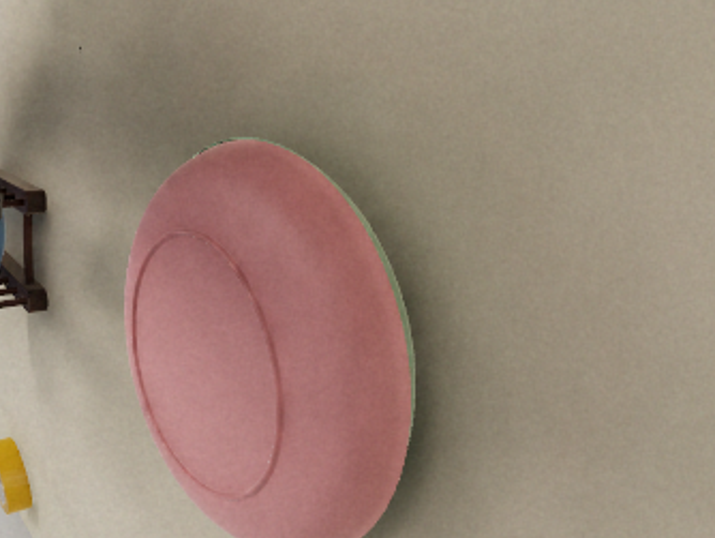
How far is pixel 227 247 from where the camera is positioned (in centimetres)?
22.5

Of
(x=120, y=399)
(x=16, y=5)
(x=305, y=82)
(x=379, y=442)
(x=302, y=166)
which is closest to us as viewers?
(x=379, y=442)

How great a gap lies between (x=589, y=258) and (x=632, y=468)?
7.1 cm

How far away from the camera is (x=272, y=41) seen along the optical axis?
0.278m

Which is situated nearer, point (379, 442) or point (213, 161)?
point (379, 442)

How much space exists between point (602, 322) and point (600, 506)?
0.065 m

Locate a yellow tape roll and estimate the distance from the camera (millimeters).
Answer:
(7, 466), 731 millimeters

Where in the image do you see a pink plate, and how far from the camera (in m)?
(279,344), 0.209 m

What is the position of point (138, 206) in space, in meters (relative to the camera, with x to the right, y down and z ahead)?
(-0.147, -0.042, 0.389)

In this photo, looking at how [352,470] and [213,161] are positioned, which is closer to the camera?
[352,470]

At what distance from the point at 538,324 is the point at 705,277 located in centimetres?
6.0

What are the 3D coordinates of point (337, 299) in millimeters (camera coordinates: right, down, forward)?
(-7, 10, 200)

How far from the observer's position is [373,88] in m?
0.239

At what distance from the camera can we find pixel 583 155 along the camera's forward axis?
0.182 m

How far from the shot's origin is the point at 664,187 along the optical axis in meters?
0.165

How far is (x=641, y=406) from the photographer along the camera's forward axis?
17.7 centimetres

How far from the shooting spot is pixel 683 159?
16.0cm

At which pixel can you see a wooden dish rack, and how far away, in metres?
(11, 271), 0.591 metres

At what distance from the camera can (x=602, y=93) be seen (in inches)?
6.88

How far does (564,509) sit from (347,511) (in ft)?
0.260
